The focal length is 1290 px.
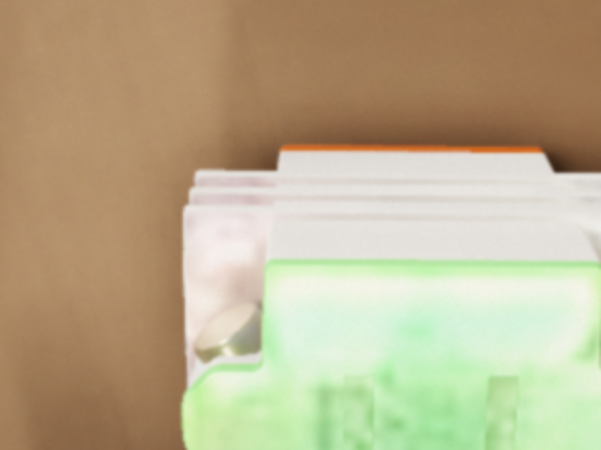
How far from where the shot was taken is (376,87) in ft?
0.383

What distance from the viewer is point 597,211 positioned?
3.83 inches

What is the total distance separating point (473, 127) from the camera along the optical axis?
118 mm

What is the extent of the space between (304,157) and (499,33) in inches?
0.83

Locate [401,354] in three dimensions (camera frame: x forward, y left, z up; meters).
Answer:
(0.091, -0.007, -0.009)

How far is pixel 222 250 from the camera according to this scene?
0.099 meters

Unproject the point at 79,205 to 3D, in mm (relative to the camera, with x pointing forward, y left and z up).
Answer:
(121, 21, 2)

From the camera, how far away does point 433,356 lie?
0.091 meters

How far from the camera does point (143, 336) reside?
0.125m

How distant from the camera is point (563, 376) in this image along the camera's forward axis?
0.300 ft

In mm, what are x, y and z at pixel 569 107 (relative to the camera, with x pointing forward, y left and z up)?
(117, -25, 11)

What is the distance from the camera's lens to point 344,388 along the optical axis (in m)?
0.092

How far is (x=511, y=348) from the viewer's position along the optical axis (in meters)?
0.091
